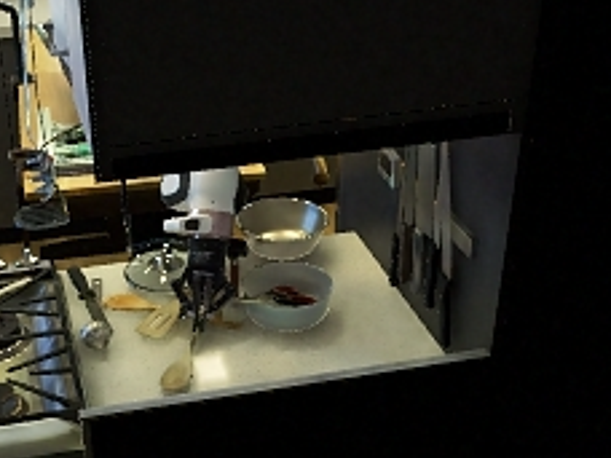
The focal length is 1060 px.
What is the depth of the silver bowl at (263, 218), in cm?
228.8
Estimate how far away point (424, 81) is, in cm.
147.3
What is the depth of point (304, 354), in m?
1.969
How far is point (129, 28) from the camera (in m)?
1.357
